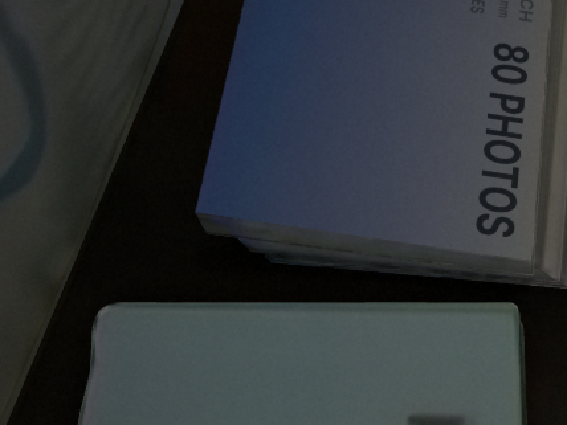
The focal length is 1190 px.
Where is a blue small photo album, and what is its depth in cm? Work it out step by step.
Position in the image: (392, 93)
Edge pixels: (232, 54), (545, 95)
Size in the image = sqrt((545 - 232)**2 + (95 - 54)**2) = 316 px
Real size ~ 12.0 cm
Distance = focal length * real size / size in the image = 1190 * 12.0 / 316 = 45.2 cm
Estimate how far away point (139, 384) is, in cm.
40.2
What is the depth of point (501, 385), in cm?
40.5
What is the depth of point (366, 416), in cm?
39.9
